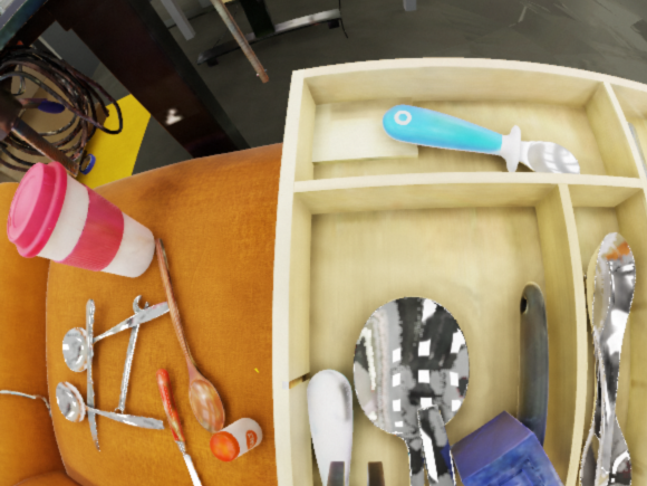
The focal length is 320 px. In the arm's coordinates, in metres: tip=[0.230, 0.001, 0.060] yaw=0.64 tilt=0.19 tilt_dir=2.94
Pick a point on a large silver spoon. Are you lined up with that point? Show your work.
Large silver spoon: pixel (411, 355)
Spot straight below the gripper: (360, 462)
Error right in the picture ~ 0.028 m
Error up in the picture ~ 0.064 m
Picture right, in the arm's axes = (cos(yaw), sin(yaw)) = (cos(0.64), sin(0.64)) = (0.802, 0.597)
Picture up, in the arm's axes = (-sin(yaw), cos(yaw)) = (-0.597, 0.802)
Move = error right * picture right + error up * picture up = 0.028 * (0.802, 0.597) + 0.064 * (-0.597, 0.802) = (-0.016, 0.068) m
New position = tip + move = (0.230, 0.001) + (-0.016, 0.068) = (0.214, 0.069) m
Length of the move = sqrt((-0.016)**2 + 0.068**2) = 0.070 m
Lined up (within 0.02 m)? 0.070 >= 0.02, so no
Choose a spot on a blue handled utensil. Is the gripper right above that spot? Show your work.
Blue handled utensil: pixel (397, 126)
Spot straight below the gripper: (360, 462)
Error right in the picture ~ 0.027 m
Error up in the picture ~ 0.193 m
Picture right, in the arm's axes = (cos(yaw), sin(yaw)) = (cos(0.64), sin(0.64)) = (0.802, 0.597)
Picture up, in the arm's axes = (-sin(yaw), cos(yaw)) = (-0.597, 0.802)
Move = error right * picture right + error up * picture up = 0.027 * (0.802, 0.597) + 0.193 * (-0.597, 0.802) = (-0.094, 0.171) m
New position = tip + move = (0.230, 0.001) + (-0.094, 0.171) = (0.136, 0.172) m
Length of the move = sqrt((-0.094)**2 + 0.171**2) = 0.195 m
Lined up (within 0.02 m)? 0.195 >= 0.02, so no
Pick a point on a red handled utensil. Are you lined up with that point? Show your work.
Red handled utensil: pixel (166, 399)
Spot straight below the gripper: (360, 462)
Error right in the picture ~ -0.230 m
Error up in the picture ~ -0.004 m
Picture right, in the arm's axes = (cos(yaw), sin(yaw)) = (cos(0.64), sin(0.64)) = (0.802, 0.597)
Picture up, in the arm's axes = (-sin(yaw), cos(yaw)) = (-0.597, 0.802)
Move = error right * picture right + error up * picture up = -0.230 * (0.802, 0.597) + (-0.004) * (-0.597, 0.802) = (-0.182, -0.141) m
New position = tip + move = (0.230, 0.001) + (-0.182, -0.141) = (0.048, -0.140) m
Length of the move = sqrt((-0.182)**2 + (-0.141)**2) = 0.230 m
Lined up (within 0.02 m)? 0.230 >= 0.02, so no
